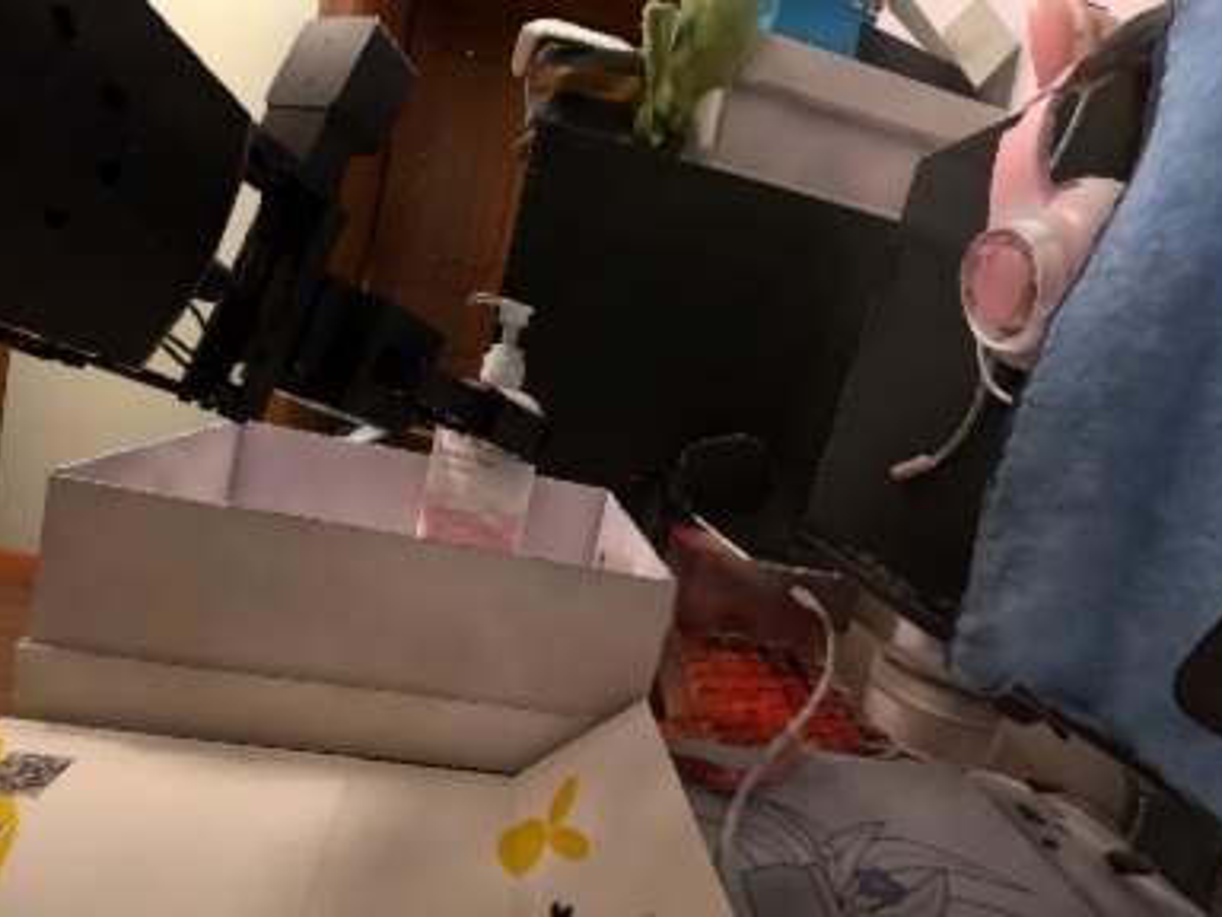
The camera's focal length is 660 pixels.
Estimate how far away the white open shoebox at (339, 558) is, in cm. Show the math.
Real size ~ 26.8 cm
Edge pixels: (42, 520), (670, 602)
Size in pixels = sqrt((670 - 42)**2 + (602 - 520)**2) = 633 px
Depth = focal length * real size / size in pixels = 660 * 26.8 / 633 = 27.9 cm
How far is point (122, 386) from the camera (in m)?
1.702
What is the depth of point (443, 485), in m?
0.411
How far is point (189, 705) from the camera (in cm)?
28.5
